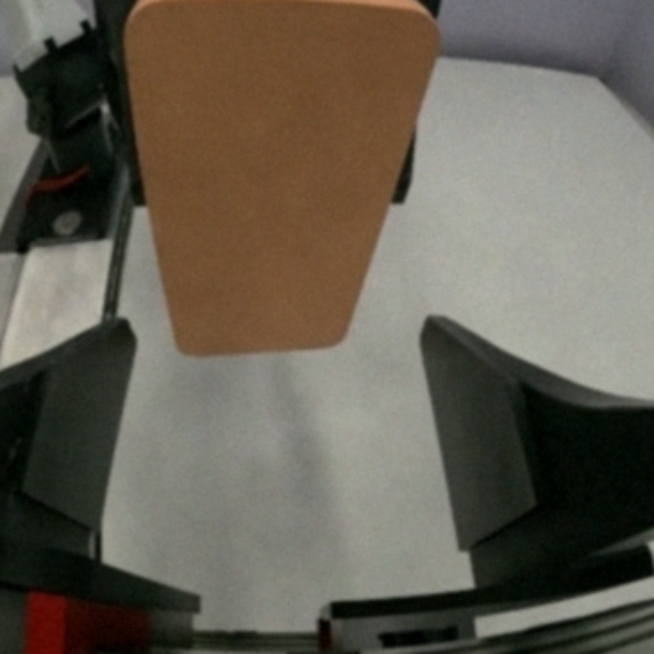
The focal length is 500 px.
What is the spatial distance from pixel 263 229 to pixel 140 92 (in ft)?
0.205

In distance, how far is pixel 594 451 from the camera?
66mm

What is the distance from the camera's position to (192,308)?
0.189 meters

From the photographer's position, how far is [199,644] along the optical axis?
0.091 metres

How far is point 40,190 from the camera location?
0.432m

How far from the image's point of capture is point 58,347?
0.352 feet

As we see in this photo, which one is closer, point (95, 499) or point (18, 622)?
point (18, 622)

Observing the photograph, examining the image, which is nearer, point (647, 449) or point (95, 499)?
point (647, 449)

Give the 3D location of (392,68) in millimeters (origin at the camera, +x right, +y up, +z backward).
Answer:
(16, 64, -114)

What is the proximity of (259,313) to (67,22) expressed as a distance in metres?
0.332

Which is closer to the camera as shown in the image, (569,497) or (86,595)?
(86,595)

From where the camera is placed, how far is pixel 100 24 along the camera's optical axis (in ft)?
0.492

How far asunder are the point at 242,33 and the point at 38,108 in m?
0.360

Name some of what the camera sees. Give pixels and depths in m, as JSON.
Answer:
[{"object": "flat rounded slab", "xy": [335, 81], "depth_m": 0.115}]

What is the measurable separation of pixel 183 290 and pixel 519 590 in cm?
14.8

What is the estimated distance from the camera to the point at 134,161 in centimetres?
13.1

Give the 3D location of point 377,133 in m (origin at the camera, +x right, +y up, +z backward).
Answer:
(0.014, 0.053, -0.131)

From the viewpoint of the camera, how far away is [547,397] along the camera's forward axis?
8.1 centimetres
